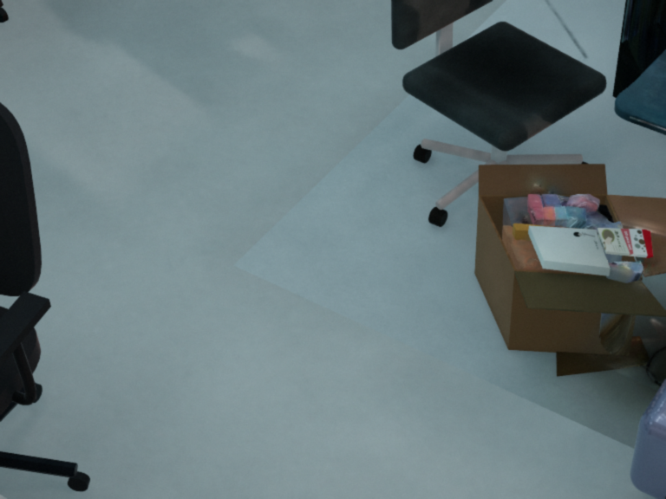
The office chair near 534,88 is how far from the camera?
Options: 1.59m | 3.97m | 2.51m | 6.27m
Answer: 3.97m
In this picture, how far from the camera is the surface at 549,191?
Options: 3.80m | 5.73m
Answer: 3.80m
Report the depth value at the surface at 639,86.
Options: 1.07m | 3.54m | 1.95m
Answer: 3.54m
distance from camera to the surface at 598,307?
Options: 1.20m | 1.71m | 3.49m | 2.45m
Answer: 3.49m
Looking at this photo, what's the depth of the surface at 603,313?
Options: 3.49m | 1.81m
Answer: 3.49m
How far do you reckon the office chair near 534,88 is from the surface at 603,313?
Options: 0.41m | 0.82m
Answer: 0.82m
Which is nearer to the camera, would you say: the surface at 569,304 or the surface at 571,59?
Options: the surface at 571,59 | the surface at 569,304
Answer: the surface at 569,304
